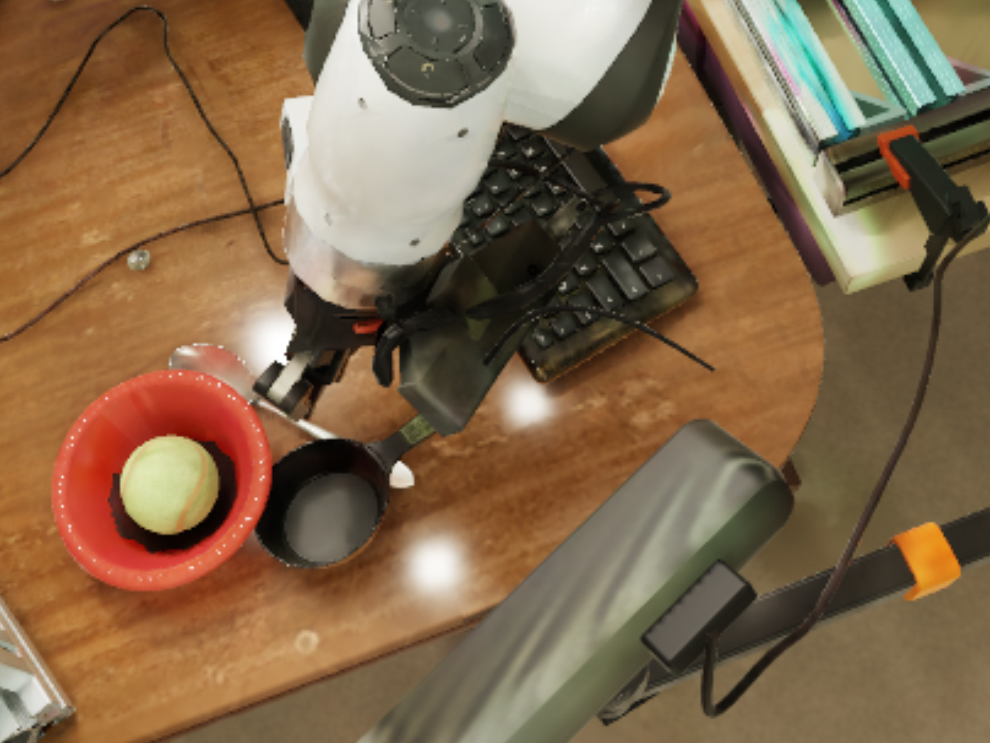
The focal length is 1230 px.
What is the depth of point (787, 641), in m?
0.442
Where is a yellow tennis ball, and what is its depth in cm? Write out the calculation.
Location: (182, 472)
Edge pixels: (120, 485), (217, 485)
Apparent size = 217 - 120 = 97 px
True size ≈ 6.3 cm
Distance = focal length * true size / apparent size = 1230 * 6.3 / 97 = 79.9 cm
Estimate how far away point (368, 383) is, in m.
0.871
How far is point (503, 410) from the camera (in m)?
0.851
